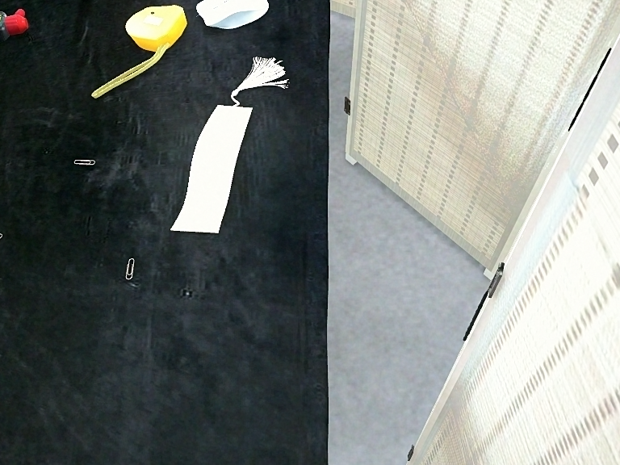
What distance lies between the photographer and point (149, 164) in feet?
2.928

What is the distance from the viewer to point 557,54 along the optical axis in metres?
1.111

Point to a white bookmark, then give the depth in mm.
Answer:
(194, 212), 841 mm

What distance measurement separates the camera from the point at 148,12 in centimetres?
101.6

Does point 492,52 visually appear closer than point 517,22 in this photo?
No

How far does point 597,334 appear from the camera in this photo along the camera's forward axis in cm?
51.7

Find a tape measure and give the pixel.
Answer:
[156,31]

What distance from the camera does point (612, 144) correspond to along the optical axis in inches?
18.14

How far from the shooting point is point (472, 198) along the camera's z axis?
150.7 centimetres

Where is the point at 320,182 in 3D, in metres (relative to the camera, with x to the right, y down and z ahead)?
(0.012, -0.063, 0.870)

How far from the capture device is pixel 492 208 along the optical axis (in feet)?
4.828

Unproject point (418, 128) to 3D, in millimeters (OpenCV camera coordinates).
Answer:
(235, -226, 1510)

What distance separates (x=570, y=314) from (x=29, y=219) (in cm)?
63.3

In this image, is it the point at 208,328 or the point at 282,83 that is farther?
the point at 282,83

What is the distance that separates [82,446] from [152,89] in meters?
0.508

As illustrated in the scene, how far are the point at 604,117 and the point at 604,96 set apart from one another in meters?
0.014

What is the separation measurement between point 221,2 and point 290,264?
460mm

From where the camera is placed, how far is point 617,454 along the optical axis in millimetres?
514

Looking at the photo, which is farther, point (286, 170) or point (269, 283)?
point (286, 170)
